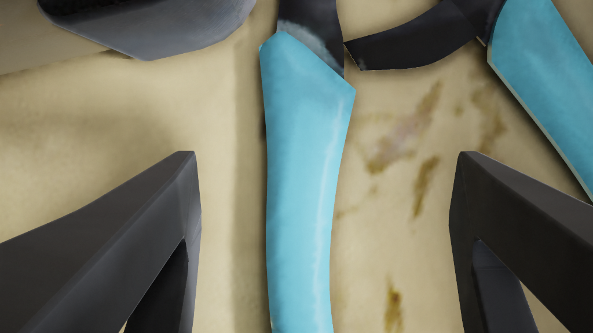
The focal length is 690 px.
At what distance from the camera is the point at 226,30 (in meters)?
0.145

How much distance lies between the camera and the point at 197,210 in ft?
0.352

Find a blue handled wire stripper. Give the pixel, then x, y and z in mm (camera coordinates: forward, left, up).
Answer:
[533,43], at (148, -50, 26)

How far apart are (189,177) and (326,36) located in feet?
0.207

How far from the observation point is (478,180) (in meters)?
0.094

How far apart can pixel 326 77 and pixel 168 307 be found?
0.070 m

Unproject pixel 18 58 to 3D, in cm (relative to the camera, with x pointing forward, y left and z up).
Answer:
(13.6, 5.4, 2.1)

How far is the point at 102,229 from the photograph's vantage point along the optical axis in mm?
67

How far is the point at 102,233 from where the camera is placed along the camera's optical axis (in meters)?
0.065

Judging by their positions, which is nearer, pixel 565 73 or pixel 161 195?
pixel 161 195

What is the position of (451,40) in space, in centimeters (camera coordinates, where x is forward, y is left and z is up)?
(15.3, -3.4, 2.8)

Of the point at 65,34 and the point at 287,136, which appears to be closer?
the point at 65,34

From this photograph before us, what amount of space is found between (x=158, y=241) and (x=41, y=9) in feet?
0.128

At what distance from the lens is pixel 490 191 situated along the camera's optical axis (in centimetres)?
8.8

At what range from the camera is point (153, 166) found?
94mm

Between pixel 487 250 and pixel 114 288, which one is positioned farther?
pixel 487 250

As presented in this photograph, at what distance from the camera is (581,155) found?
151 millimetres
